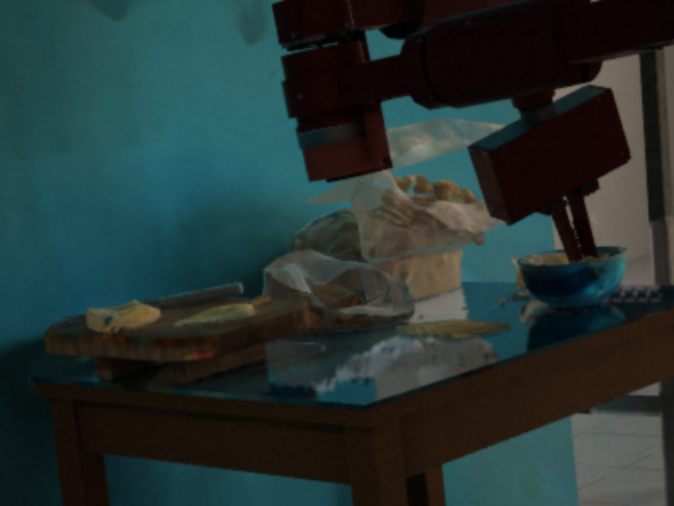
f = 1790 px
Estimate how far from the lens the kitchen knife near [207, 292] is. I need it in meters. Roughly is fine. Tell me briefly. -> Approximately 1.9 m.
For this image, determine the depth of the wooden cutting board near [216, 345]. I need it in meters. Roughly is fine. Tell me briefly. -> Close to 1.7 m.
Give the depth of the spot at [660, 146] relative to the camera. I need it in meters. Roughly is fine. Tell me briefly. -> 3.7 m or so.
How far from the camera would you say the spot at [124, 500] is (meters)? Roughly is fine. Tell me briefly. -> 2.0 m or so.
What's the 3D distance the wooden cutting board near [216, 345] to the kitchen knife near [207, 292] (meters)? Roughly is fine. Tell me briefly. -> 0.2 m or so.
